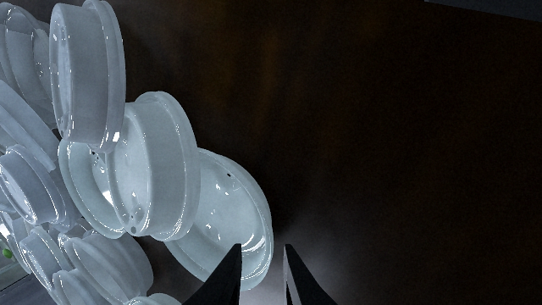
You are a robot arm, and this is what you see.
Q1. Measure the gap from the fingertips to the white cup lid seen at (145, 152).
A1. 7.2 centimetres.

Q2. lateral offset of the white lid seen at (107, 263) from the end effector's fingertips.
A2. 12.9 centimetres left.

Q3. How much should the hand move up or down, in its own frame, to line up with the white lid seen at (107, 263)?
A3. 6.7 centimetres down.

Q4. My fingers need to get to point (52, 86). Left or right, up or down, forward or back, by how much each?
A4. 13.9 centimetres left; 7.1 centimetres up; 7.1 centimetres forward.

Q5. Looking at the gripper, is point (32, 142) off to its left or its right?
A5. Left.

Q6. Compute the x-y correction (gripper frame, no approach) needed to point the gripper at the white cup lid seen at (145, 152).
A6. 5.3 centimetres left; 4.5 centimetres up.

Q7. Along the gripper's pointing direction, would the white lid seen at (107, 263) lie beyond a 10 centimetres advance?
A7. No.

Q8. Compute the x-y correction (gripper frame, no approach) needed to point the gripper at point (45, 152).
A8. 17.6 centimetres left; 1.9 centimetres up.

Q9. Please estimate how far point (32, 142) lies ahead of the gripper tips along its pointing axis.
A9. 7.9 centimetres.

